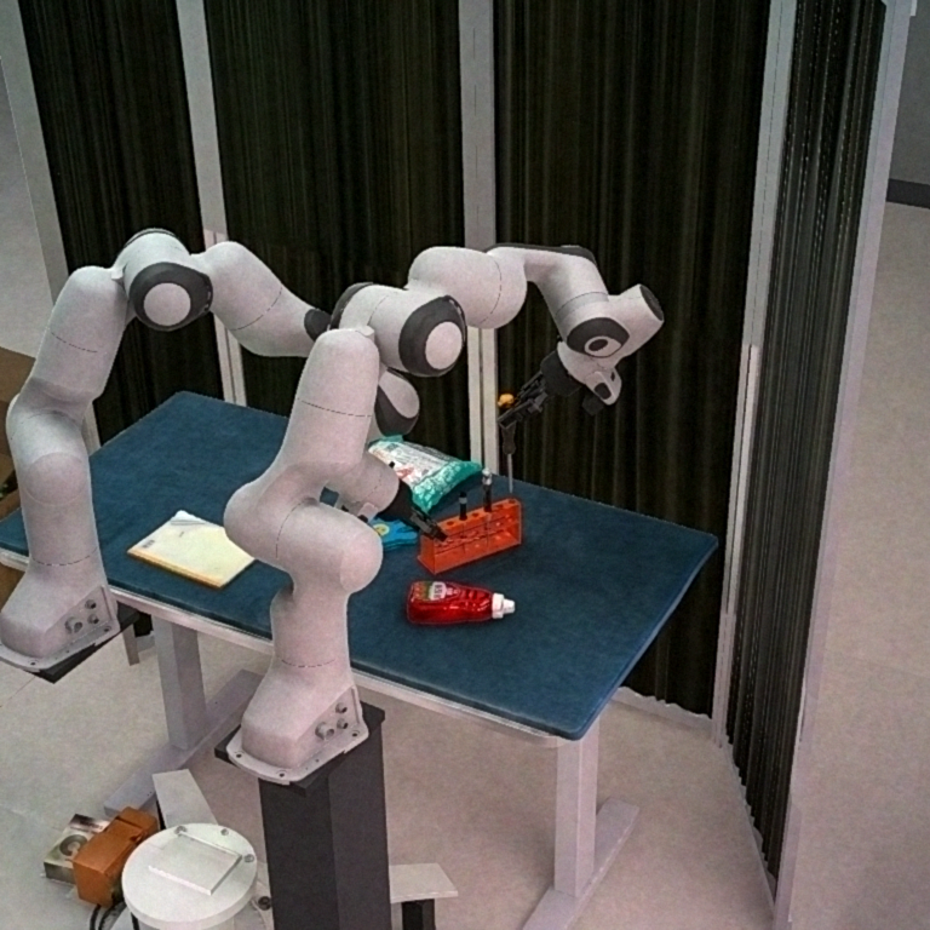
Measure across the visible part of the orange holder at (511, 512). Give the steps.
Physical size ~ 18.9 cm
Edge pixels: (421, 553), (520, 518)
Apparent size = sqrt((520 - 421)**2 + (553 - 518)**2) = 105 px
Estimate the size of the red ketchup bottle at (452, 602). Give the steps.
Physical size ~ 17.6 cm
Edge pixels: (408, 602), (514, 602)
Apparent size = 514 - 408 = 106 px
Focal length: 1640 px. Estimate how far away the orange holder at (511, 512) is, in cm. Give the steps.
Distance from the camera = focal length * physical size / apparent size = 1640 * 18.9 / 105 = 295.2 cm
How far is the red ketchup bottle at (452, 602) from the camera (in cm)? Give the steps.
Distance from the camera = focal length * physical size / apparent size = 1640 * 17.6 / 106 = 272.3 cm
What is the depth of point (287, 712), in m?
2.39
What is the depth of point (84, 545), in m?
2.62
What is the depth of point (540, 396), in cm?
271.9
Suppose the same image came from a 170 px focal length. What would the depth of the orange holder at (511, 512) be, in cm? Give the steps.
Distance from the camera = focal length * physical size / apparent size = 170 * 18.9 / 105 = 30.6 cm
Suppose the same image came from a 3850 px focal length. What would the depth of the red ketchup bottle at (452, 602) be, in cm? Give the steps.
Distance from the camera = focal length * physical size / apparent size = 3850 * 17.6 / 106 = 639.2 cm
